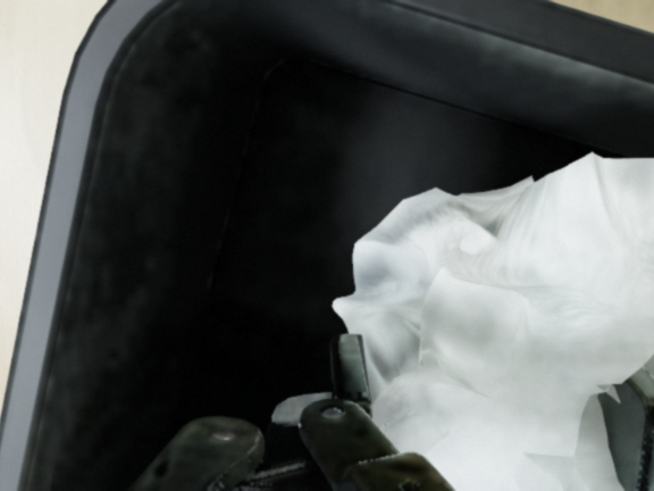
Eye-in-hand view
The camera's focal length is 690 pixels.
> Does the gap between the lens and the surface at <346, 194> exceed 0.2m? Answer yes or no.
Yes
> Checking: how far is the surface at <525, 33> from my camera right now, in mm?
Its depth is about 110mm.
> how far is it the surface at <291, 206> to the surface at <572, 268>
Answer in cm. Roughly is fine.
Just about 16cm.
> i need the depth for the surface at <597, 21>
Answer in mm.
About 110mm from the camera.
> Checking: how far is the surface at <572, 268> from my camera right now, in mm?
I'd say 130mm.
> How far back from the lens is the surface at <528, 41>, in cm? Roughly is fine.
I'd estimate 11cm.
